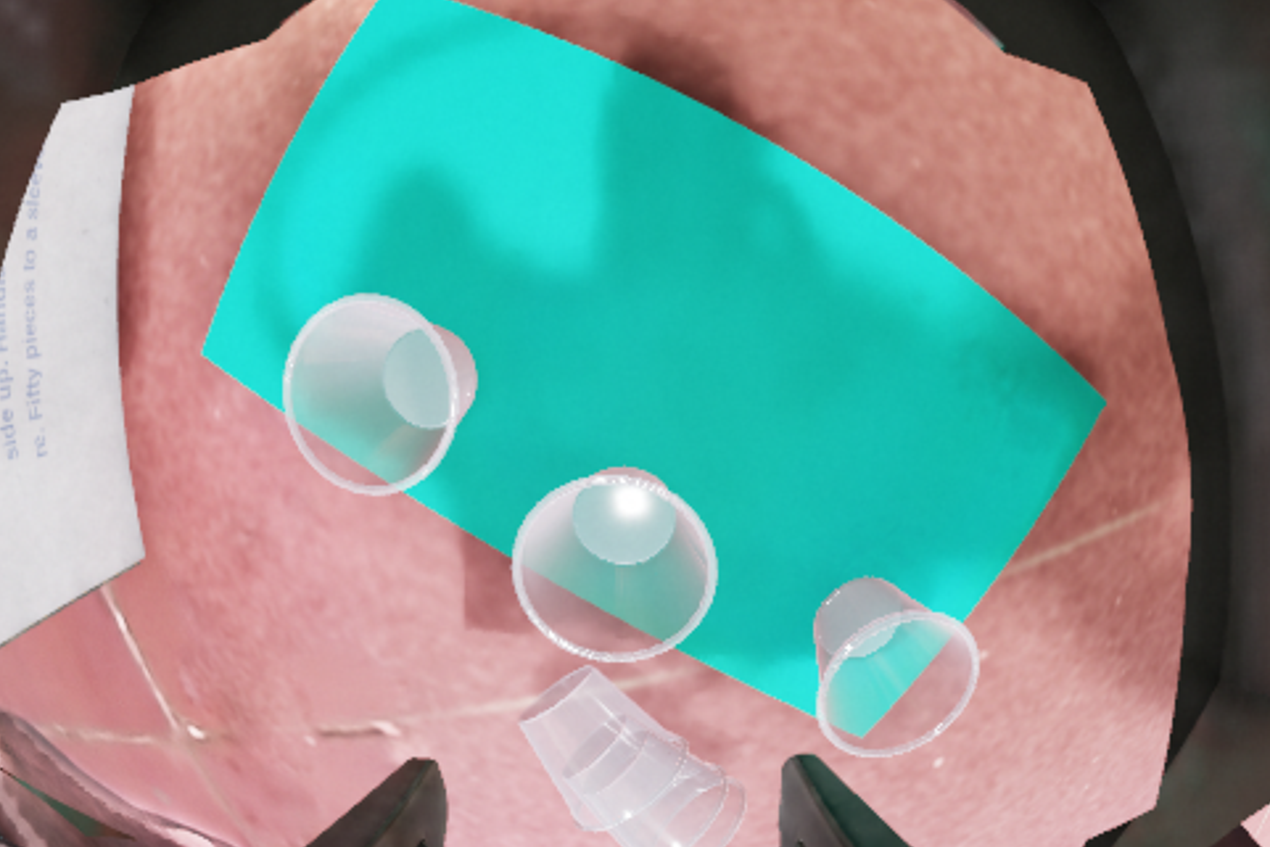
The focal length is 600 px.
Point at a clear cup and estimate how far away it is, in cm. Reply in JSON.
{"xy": [896, 692], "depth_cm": 13.8}
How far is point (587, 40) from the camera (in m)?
0.131
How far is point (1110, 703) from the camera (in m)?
0.162
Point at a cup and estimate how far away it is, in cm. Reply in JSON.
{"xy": [584, 547], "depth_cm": 15.3}
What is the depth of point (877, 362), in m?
0.138
